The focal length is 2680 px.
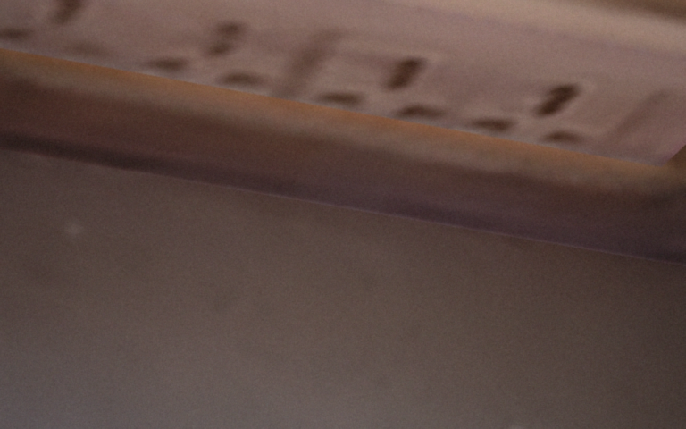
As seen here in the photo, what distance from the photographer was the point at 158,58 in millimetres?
597

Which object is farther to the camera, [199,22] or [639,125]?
[639,125]

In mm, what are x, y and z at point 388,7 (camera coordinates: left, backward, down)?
(-10, -573, -44)

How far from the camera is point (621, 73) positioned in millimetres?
597

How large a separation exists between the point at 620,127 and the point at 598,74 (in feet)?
0.09

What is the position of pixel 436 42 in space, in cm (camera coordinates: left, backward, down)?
(-2.0, -58.6, -3.8)

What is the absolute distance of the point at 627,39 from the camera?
0.58 m

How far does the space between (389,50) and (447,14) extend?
0.02 m

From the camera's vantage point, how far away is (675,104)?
2.002 feet

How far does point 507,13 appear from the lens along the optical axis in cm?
57.7

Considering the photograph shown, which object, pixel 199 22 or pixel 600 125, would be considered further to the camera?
pixel 600 125

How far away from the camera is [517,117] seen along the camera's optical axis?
618 mm

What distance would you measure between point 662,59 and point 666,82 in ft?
0.04

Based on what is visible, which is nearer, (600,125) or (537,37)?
(537,37)

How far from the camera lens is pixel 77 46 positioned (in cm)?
59.3

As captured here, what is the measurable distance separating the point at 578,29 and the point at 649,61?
20 millimetres

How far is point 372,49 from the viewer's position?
59.0 centimetres

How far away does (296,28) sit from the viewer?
582mm

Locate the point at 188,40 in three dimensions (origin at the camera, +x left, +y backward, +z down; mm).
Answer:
(34, -589, -38)

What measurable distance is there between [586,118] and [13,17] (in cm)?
13.4

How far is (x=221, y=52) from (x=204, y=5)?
0.02 meters
